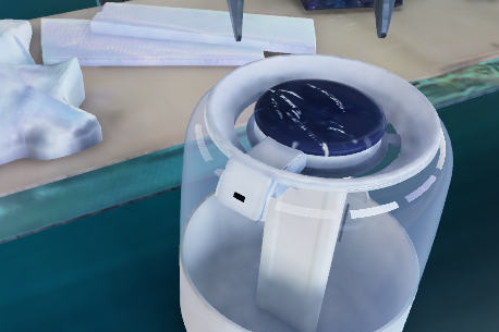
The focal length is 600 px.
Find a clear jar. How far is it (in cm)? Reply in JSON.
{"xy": [336, 329], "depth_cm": 34.6}
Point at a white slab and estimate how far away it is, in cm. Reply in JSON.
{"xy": [142, 24], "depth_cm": 80.6}
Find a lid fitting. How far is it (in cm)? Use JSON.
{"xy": [313, 140], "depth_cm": 32.1}
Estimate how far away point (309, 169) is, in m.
0.33
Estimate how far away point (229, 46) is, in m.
0.79
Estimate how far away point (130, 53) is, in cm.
77.7
